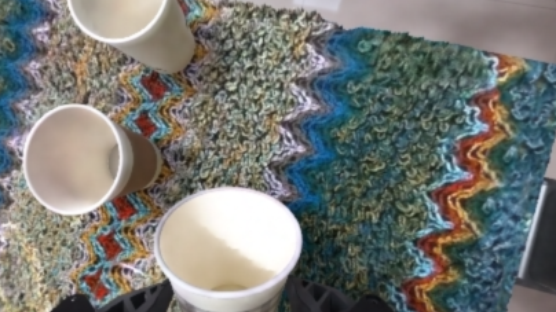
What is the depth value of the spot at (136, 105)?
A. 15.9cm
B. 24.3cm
B. 24.3cm
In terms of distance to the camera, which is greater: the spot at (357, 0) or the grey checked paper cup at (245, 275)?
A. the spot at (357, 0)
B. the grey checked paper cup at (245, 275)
A. the spot at (357, 0)
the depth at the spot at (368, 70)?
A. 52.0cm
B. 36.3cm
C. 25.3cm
C. 25.3cm
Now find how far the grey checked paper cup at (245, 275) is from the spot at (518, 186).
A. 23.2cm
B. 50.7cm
A. 23.2cm
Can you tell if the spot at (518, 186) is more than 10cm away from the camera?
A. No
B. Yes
B. Yes
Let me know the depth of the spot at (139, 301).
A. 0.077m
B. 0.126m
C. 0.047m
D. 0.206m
B. 0.126m
